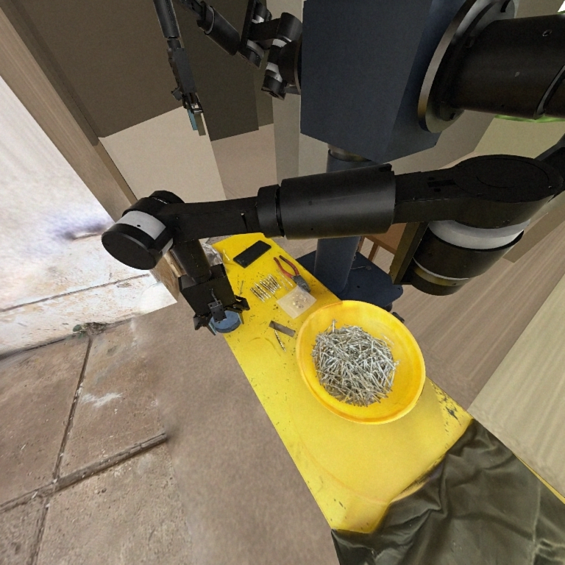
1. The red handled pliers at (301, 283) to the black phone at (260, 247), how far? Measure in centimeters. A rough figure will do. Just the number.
25
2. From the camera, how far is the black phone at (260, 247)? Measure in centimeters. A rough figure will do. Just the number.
79
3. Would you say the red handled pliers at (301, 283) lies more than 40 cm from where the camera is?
yep
